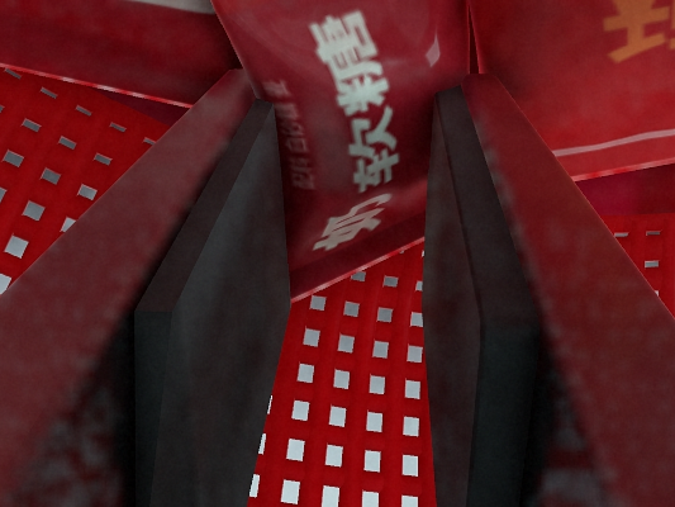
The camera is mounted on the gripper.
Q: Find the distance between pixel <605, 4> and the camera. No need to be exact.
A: About 7cm
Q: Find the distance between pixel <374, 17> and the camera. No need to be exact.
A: About 8cm
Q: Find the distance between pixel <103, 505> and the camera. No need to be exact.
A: About 4cm
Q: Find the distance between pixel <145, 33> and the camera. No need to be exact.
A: About 8cm
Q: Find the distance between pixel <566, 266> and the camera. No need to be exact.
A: About 4cm
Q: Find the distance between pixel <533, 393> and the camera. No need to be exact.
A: About 4cm
